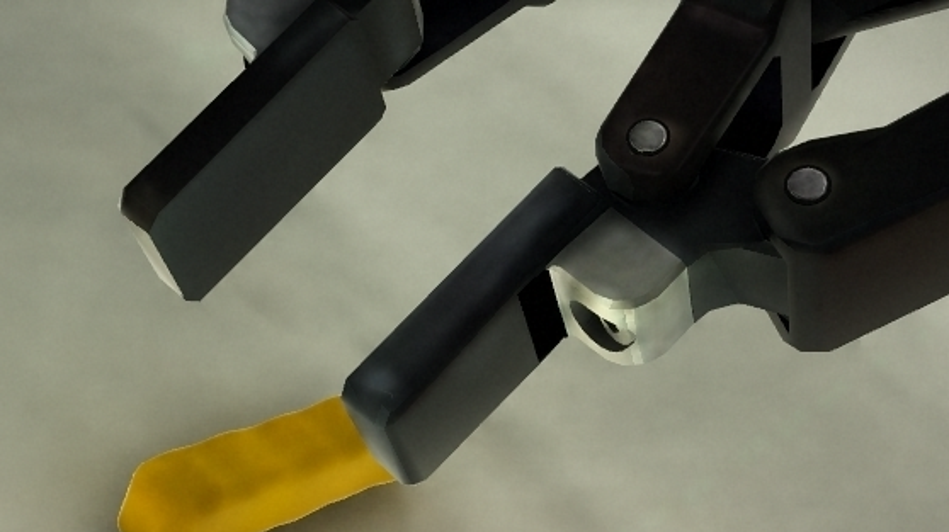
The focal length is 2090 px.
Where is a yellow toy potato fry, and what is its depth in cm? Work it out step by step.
Location: (295, 447)
Edges: (227, 431), (267, 530)
Size in the image = √((267 − 227)² + (530 − 431)²) = 107 px
Physical size ≈ 1.5 cm
Distance = focal length × physical size ÷ size in the image = 2090 × 1.5 ÷ 107 = 29.3 cm
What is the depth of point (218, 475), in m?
0.277
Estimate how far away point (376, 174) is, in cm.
38.5
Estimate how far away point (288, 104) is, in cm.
25.6
